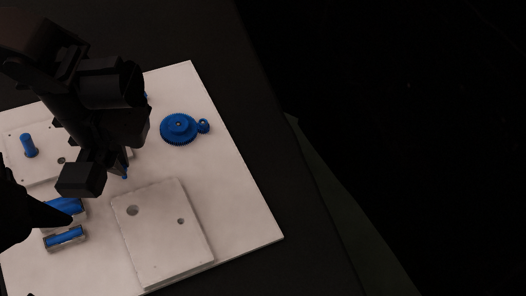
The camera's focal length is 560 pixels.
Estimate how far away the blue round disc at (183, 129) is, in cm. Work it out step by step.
Real span ≈ 6.2 cm
Opposite edges: (159, 129), (197, 129)
Apparent span = 197 − 159 = 38 px
Depth = focal length × real span / apparent span = 560 × 6.2 / 38 = 91.4 cm
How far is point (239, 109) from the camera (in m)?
0.984
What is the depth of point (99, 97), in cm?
66.9
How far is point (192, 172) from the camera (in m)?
0.895
